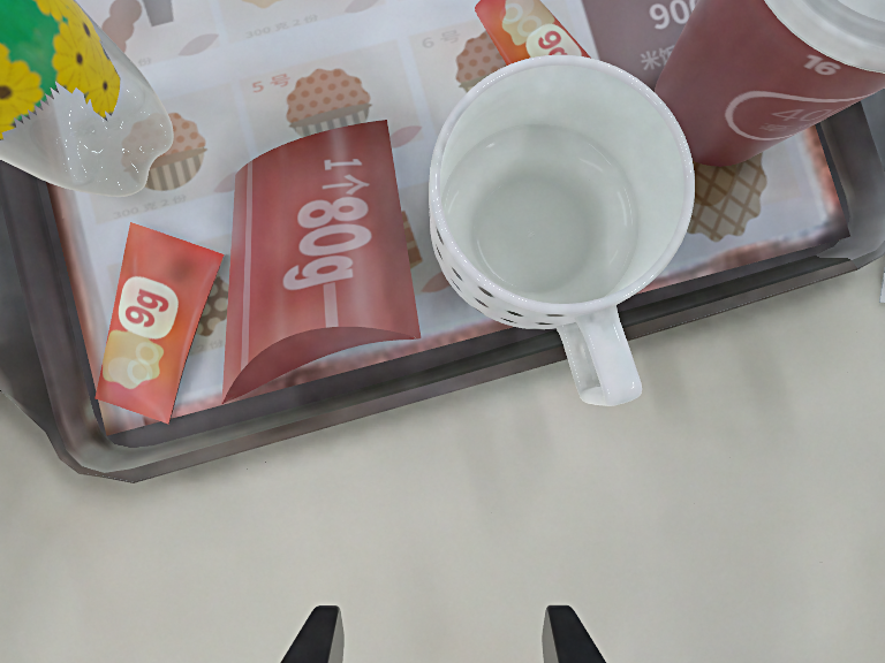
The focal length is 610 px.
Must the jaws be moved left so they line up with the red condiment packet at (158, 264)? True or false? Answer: True
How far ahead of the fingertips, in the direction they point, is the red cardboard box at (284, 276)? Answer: 153 mm
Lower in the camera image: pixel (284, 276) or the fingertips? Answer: The fingertips
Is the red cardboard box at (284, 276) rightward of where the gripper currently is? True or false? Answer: False
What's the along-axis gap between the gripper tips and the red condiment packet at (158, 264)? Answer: 193 mm
